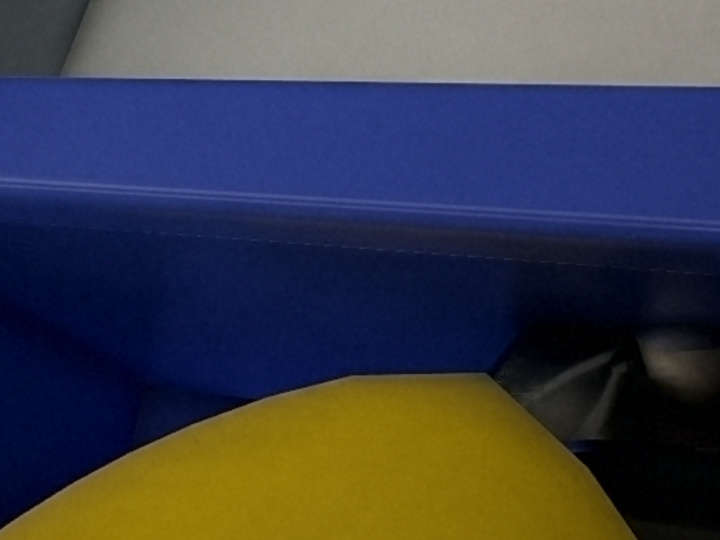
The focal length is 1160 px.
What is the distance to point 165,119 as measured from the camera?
7.2 cm

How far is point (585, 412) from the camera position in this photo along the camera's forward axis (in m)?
0.085

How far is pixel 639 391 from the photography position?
0.276 feet

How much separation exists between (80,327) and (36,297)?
0.42 inches

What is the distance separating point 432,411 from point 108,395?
0.079m

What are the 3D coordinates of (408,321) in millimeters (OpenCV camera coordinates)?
(4, 4, 93)

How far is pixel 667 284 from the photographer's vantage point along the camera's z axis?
7.4 cm

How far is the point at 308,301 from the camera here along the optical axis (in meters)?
0.092

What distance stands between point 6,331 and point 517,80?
0.072 meters

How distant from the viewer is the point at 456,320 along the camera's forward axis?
90mm

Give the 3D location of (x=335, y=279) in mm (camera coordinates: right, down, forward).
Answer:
(-2, 1, 85)

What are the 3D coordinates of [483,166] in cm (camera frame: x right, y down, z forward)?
(0.7, -0.6, 6.5)

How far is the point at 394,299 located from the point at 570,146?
0.087ft

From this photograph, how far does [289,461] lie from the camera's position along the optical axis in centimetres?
6.3

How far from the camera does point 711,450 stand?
0.085 metres

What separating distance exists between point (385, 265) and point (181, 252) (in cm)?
1.6

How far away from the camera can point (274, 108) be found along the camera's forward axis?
7.0 cm
